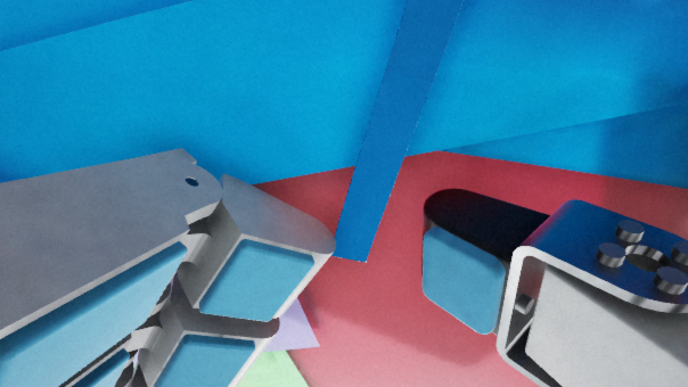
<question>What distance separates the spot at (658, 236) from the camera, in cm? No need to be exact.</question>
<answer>7 centimetres</answer>
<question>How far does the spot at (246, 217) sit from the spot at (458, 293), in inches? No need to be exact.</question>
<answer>2 inches</answer>
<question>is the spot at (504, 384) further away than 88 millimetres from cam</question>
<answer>yes</answer>
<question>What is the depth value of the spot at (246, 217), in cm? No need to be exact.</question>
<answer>9 centimetres</answer>
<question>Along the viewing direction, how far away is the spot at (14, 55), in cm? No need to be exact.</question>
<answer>8 centimetres</answer>
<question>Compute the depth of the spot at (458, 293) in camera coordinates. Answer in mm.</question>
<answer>91 millimetres</answer>
